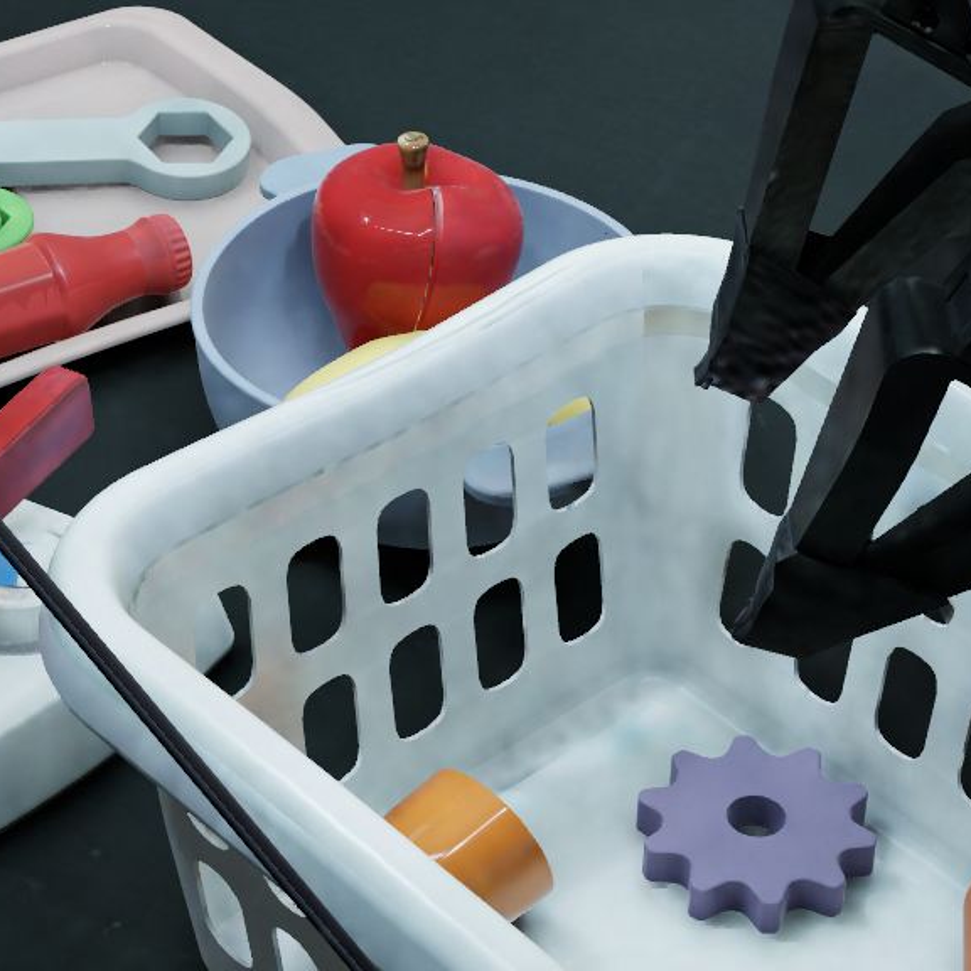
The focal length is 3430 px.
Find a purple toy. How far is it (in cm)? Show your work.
Pixel: (713, 801)
Edge pixels: (637, 812), (874, 857)
Apparent size = √((874 - 637)² + (857 - 812)²) = 241 px
Actual size ≈ 5.4 cm
Distance = focal length × actual size / apparent size = 3430 × 5.4 / 241 = 76.9 cm
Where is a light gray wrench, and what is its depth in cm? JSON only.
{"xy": [46, 162], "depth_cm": 96.9}
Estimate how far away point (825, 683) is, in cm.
82.5
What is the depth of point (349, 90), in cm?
103.0
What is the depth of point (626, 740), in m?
0.800
